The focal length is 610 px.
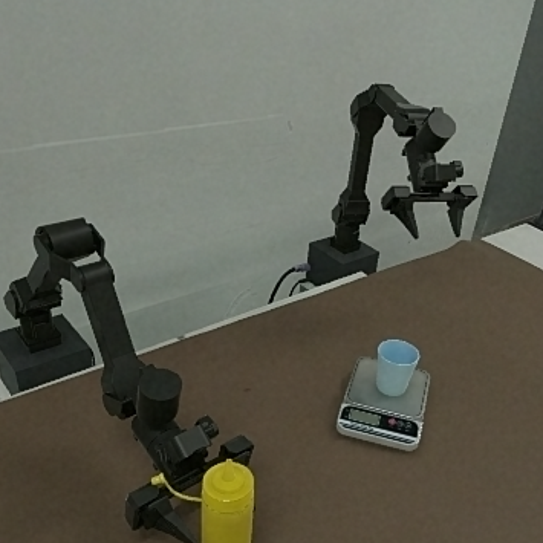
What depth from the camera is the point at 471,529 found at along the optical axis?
2.899 ft

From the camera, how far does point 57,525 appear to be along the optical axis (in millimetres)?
876

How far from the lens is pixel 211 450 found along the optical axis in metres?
1.011

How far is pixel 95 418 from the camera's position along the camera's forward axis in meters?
1.064

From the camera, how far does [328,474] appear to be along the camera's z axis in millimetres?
973

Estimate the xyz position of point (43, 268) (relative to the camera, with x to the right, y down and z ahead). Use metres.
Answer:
(-0.357, 0.001, 1.018)

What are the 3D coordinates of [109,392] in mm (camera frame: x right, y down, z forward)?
(-232, 181, 907)

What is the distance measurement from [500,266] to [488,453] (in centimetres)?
76.7

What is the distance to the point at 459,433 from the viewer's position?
106.7 centimetres

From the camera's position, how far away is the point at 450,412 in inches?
43.98

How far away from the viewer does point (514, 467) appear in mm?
998

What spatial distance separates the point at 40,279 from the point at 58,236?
0.521ft
